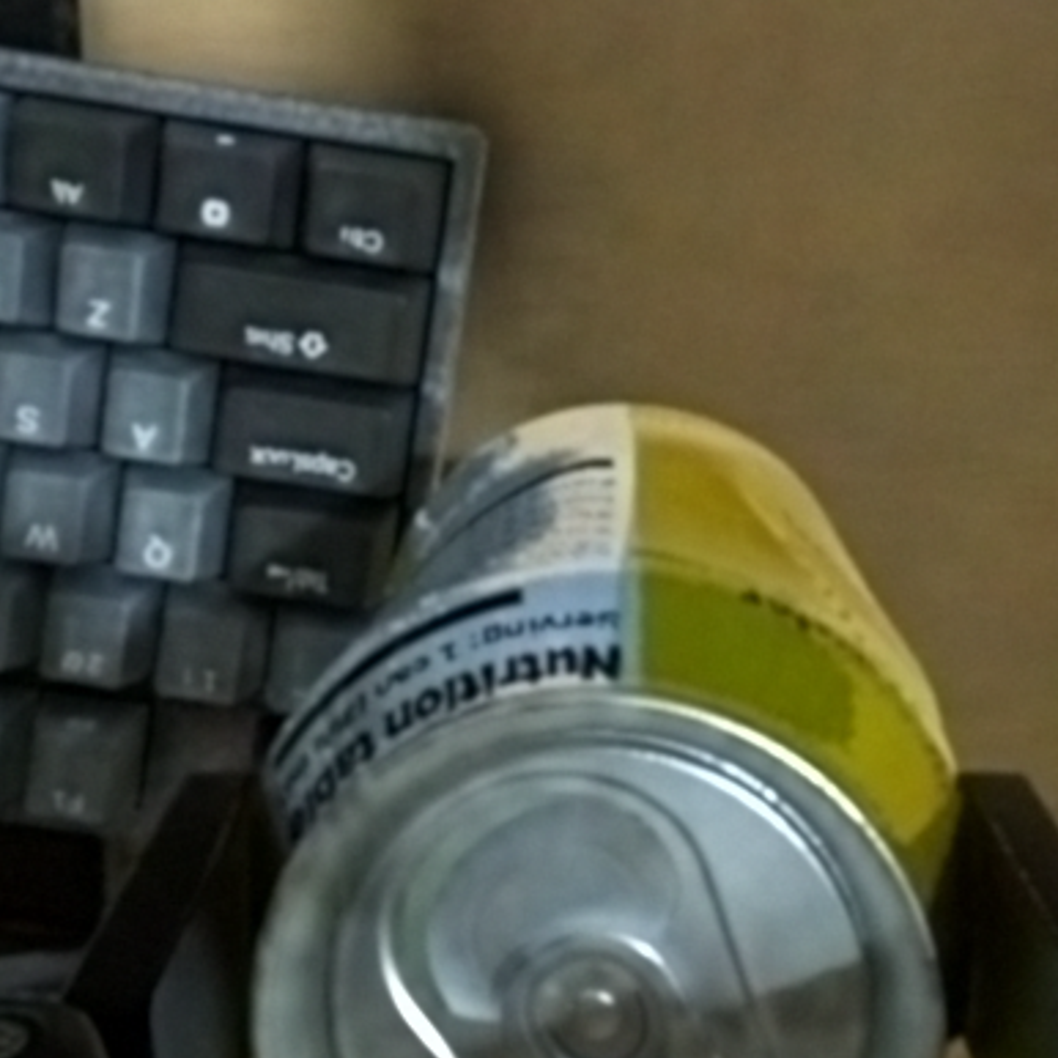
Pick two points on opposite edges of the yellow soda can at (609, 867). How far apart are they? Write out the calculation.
True size ≈ 5.9 cm
Endpoints: (249, 867), (972, 867)
Size in pixels = 972 - 249 = 723 px
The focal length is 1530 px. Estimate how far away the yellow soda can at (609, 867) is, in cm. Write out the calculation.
Depth = focal length × true size / size in pixels = 1530 × 5.9 / 723 = 12.5 cm
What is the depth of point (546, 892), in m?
0.122
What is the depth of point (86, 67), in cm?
25.0
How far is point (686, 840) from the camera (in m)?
0.119
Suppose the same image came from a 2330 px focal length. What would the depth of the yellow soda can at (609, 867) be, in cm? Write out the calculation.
Depth = focal length × true size / size in pixels = 2330 × 5.9 / 723 = 19.0 cm
